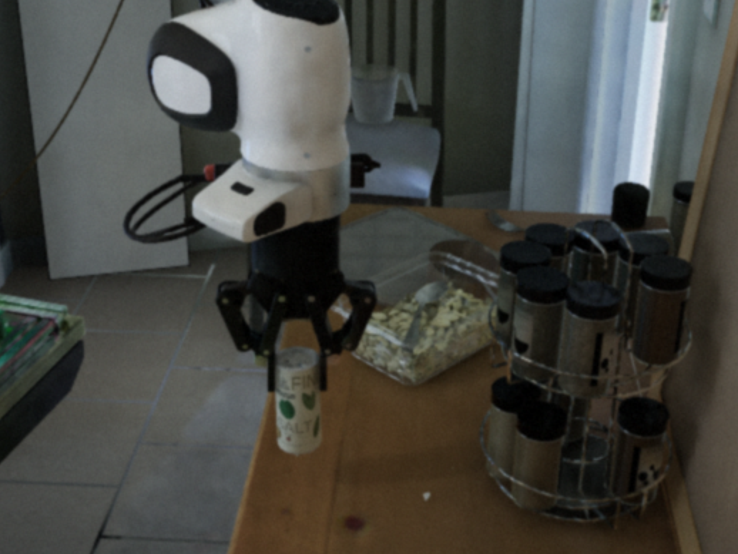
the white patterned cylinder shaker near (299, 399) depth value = 107 centimeters.
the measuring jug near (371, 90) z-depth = 296 centimeters.
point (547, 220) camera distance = 165 centimeters.
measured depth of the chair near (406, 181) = 274 centimeters.
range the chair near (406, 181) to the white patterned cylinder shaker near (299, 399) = 171 centimeters.
